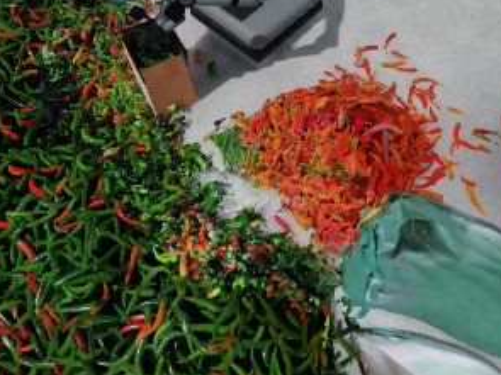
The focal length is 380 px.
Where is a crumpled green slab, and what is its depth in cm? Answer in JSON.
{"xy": [432, 258], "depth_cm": 121.9}
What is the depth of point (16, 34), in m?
1.649
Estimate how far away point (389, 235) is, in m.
1.318
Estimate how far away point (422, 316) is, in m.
1.241
